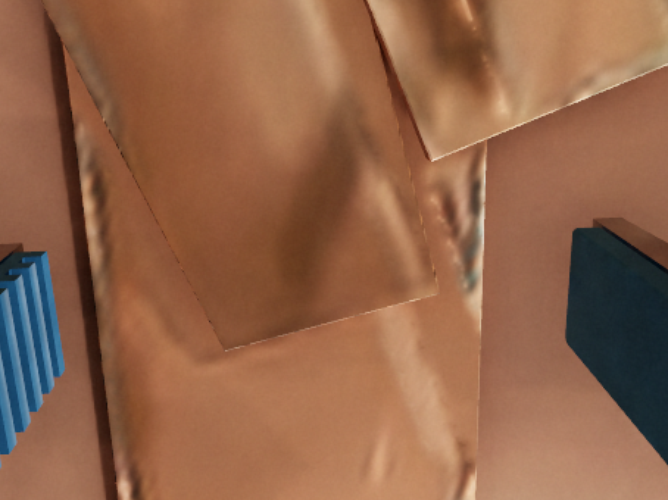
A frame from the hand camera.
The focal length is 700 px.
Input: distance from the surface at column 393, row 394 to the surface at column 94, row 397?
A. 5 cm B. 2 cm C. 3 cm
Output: A
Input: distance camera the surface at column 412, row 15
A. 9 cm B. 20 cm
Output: A
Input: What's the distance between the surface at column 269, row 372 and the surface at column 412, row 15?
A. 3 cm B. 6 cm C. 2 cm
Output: B
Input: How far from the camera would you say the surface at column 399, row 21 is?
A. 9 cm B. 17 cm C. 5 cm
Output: A
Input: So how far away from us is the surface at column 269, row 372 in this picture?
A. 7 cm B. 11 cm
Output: B
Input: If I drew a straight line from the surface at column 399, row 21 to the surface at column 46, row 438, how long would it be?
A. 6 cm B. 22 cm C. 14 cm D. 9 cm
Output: D
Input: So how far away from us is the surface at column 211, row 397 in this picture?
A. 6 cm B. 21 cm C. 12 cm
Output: C
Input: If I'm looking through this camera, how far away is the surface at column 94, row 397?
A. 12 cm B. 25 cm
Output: A
